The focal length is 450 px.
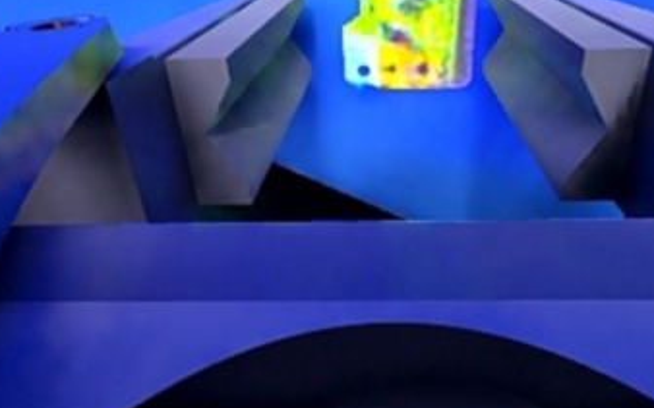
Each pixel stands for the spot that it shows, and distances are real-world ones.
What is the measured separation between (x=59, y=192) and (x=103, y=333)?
3.9 cm

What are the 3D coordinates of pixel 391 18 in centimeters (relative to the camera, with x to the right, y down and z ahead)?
(1.7, -4.7, 10.4)

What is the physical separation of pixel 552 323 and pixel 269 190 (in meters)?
0.185

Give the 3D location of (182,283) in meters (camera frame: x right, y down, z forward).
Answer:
(-0.006, 0.003, 0.021)

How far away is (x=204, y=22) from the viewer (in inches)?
2.66

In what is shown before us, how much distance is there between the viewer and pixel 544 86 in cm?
7.0

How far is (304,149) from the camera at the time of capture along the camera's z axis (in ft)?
0.434

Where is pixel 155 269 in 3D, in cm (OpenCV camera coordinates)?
(-0.7, 0.2, 2.2)

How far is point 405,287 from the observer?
1.9cm

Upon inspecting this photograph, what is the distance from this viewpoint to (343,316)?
0.018 metres

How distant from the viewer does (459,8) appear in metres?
0.100

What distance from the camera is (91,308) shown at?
2.0 cm

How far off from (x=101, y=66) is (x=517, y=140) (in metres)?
0.110

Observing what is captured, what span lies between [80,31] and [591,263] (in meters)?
0.046

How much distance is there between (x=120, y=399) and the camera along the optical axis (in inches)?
0.64

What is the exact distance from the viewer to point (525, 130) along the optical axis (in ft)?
0.235
